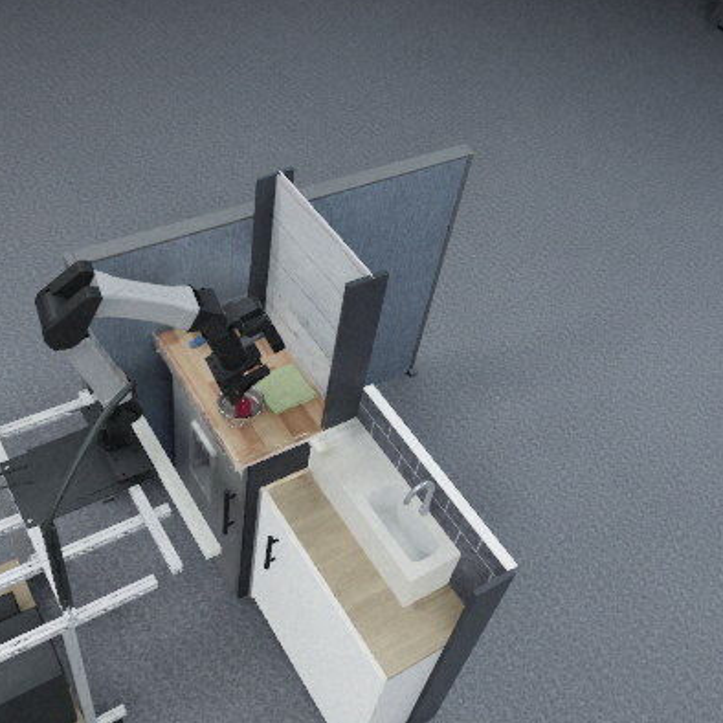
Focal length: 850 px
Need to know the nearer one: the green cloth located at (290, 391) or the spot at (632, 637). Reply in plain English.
Between the green cloth located at (290, 391) and the spot at (632, 637), the one that comes first in depth is the green cloth located at (290, 391).
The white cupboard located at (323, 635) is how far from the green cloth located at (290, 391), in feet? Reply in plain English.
Between the green cloth located at (290, 391) and the white cupboard located at (323, 635), the distance is 1.7 feet.
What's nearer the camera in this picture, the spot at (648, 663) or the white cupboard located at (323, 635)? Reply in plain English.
Weighing the spot at (648, 663) against the white cupboard located at (323, 635) for camera distance, the nearer is the white cupboard located at (323, 635).
